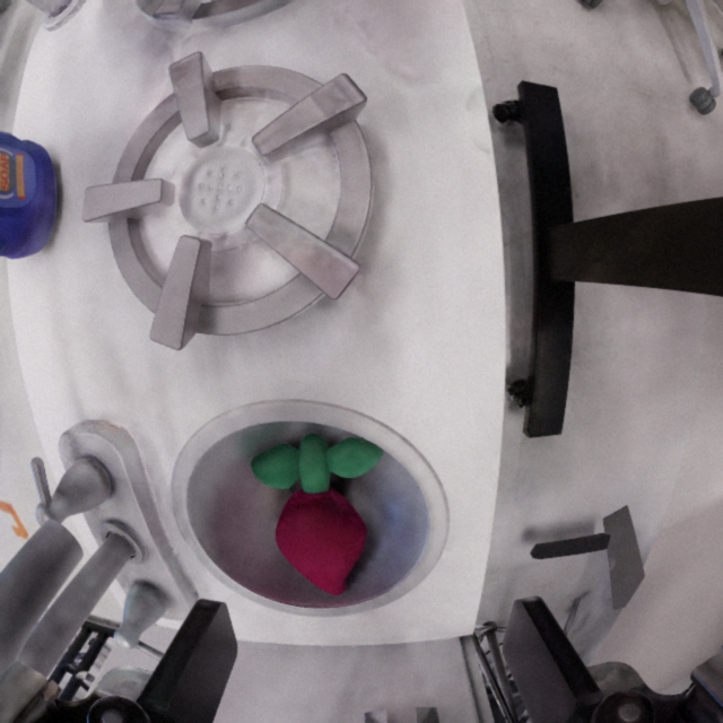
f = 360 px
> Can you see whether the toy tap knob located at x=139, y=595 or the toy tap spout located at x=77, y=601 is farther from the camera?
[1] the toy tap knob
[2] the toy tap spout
1
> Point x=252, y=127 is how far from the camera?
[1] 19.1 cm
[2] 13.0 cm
2
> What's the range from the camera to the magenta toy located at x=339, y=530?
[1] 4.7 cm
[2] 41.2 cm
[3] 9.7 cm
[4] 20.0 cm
4
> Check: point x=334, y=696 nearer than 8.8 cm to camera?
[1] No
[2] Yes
1
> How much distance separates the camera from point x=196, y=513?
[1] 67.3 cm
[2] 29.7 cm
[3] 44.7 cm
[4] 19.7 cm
4
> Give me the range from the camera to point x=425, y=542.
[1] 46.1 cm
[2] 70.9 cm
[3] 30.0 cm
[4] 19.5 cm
4
